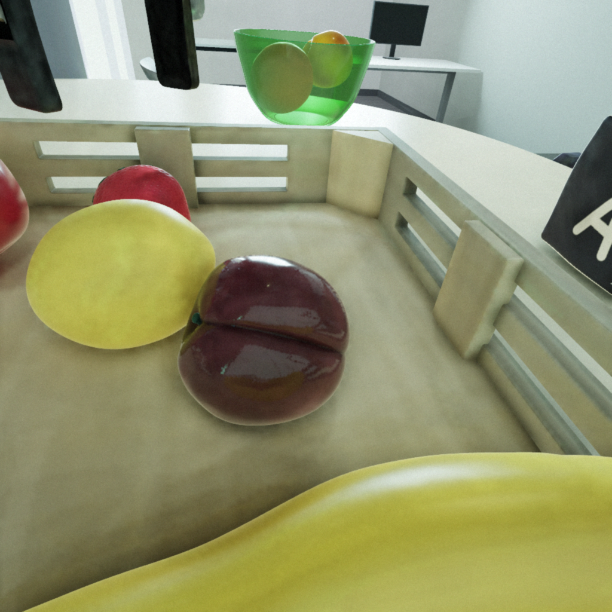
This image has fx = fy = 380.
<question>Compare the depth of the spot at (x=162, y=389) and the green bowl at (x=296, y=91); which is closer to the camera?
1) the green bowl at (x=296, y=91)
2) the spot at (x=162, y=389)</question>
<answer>2)</answer>
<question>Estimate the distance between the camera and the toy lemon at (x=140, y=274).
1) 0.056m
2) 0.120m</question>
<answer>2)</answer>
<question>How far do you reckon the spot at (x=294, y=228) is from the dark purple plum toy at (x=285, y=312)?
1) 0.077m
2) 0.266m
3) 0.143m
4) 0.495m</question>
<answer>3)</answer>
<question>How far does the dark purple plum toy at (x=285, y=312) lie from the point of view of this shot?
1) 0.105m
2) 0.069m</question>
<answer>1)</answer>
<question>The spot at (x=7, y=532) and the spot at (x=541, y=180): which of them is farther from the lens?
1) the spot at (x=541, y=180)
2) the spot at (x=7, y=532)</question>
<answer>1)</answer>
